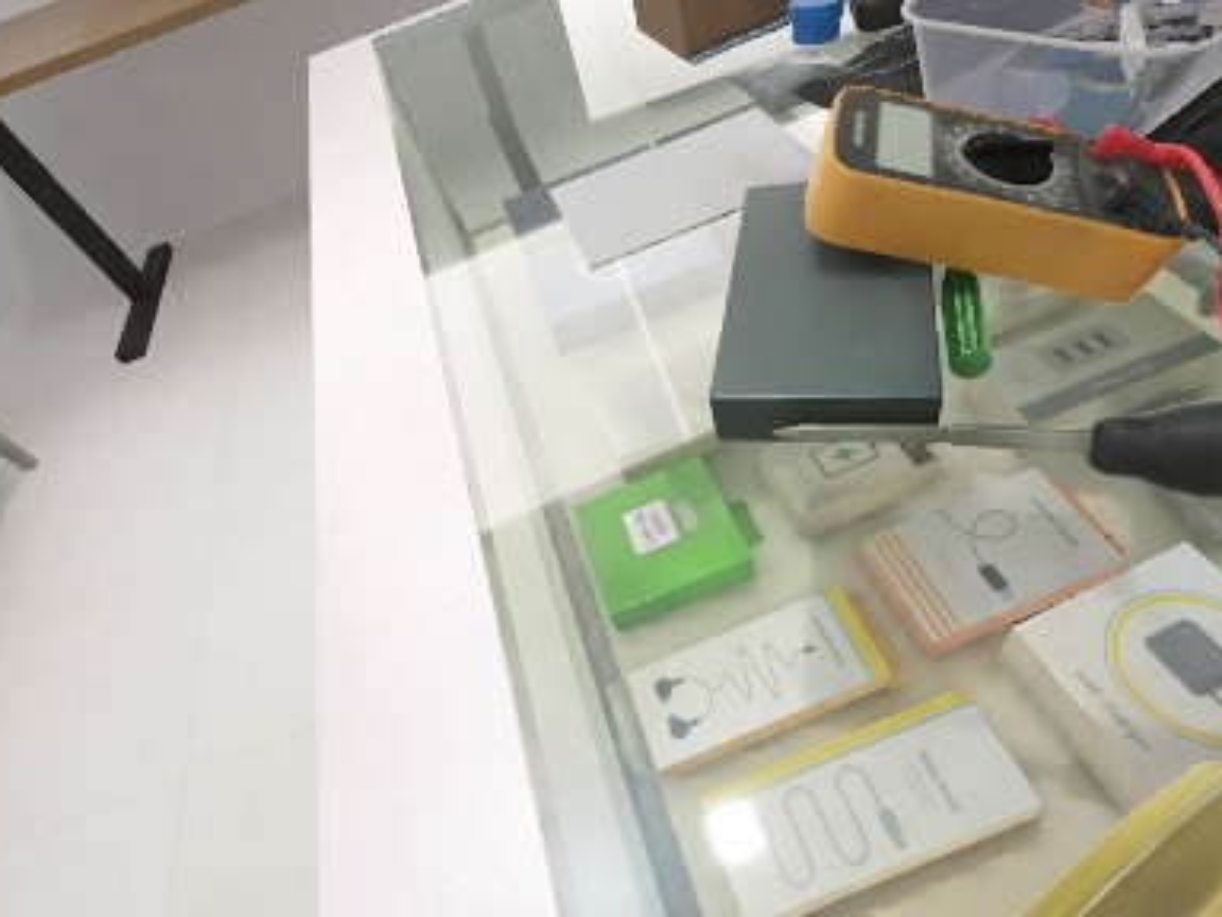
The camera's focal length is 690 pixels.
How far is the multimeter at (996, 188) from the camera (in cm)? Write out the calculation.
Actual size ≈ 14.1 cm
Endpoints: (817, 150), (1202, 233)
Size in the image = sqrt((1202 - 817)^2 + (233 - 150)^2) = 394 px
Distance = focal length * actual size / size in the image = 690 * 14.1 / 394 = 24.7 cm
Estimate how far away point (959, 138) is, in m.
0.286
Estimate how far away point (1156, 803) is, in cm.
16.8
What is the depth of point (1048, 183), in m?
0.272
